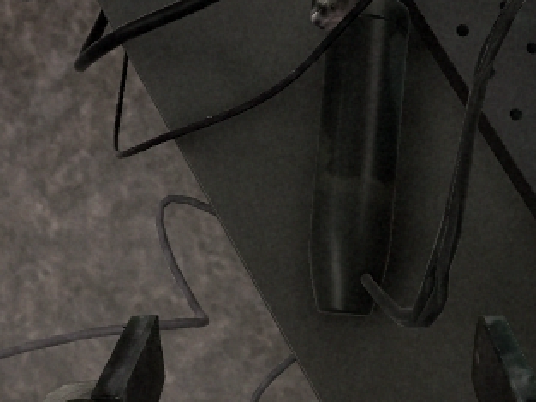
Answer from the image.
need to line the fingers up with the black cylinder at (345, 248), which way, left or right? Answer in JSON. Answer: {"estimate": "right"}
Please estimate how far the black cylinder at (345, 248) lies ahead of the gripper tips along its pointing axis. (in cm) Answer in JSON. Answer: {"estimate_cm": 9.8}
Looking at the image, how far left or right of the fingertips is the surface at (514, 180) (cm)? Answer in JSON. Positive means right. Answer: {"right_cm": 10.0}
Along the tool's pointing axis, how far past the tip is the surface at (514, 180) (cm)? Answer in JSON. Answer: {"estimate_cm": 14.9}
